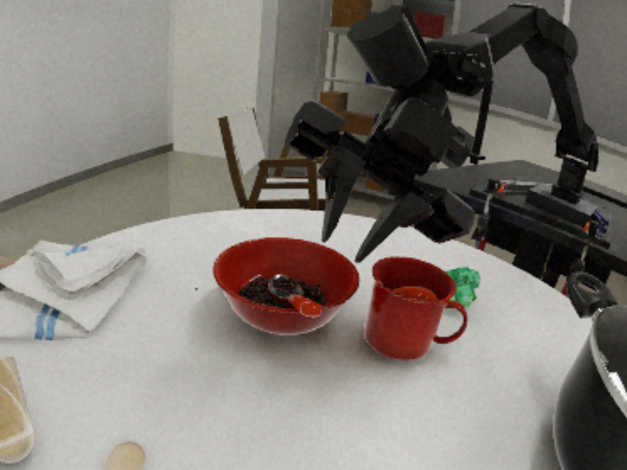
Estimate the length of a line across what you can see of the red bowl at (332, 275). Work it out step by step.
Real size ≈ 14.6 cm
Opposite edges: (219, 286), (358, 286)
Size in pixels = 358 − 219 = 139 px
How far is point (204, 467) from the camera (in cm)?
27.3
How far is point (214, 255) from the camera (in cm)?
57.2
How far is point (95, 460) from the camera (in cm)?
26.2
